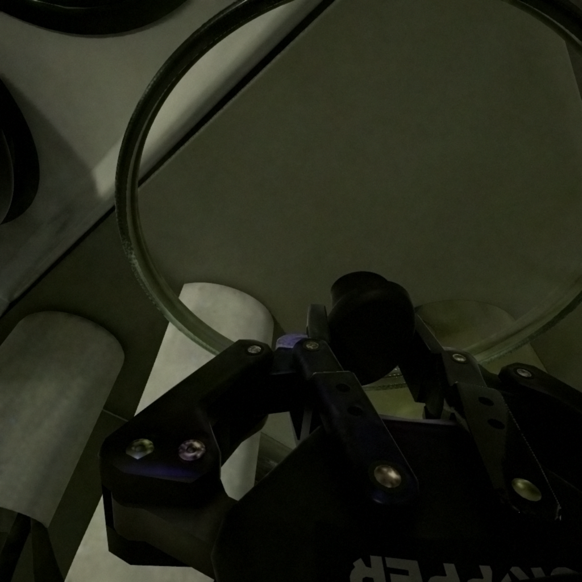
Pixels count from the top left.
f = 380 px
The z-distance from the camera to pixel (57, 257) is 35.4 centimetres.
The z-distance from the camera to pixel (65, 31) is 22.9 centimetres.
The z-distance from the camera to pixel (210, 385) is 9.7 centimetres.
